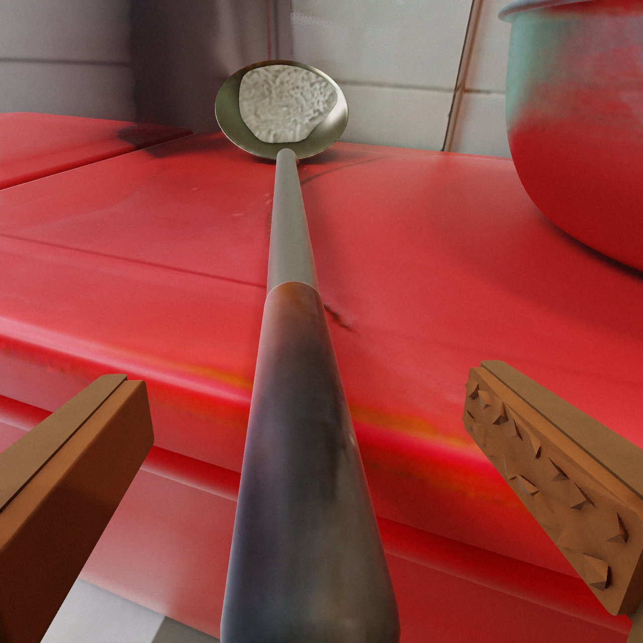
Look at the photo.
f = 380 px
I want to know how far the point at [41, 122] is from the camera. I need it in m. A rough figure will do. approximately 0.55 m
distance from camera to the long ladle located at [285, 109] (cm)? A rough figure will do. approximately 45 cm
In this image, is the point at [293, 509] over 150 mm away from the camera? no
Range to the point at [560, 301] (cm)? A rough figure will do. approximately 19 cm
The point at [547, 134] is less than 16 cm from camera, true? no
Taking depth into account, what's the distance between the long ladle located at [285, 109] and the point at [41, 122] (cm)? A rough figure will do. approximately 38 cm
